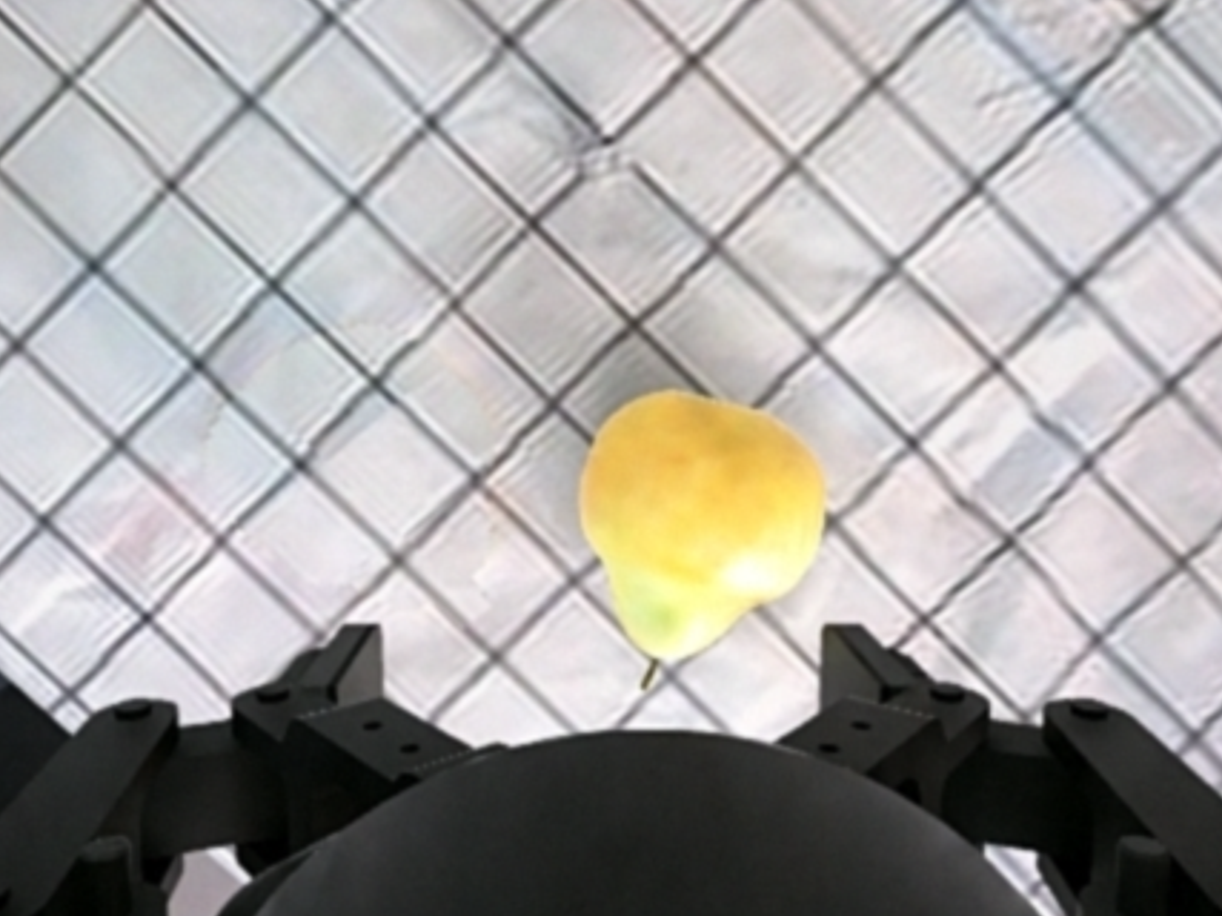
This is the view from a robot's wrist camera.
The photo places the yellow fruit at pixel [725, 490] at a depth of 272 millimetres.
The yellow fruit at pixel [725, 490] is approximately 69 millimetres in width.
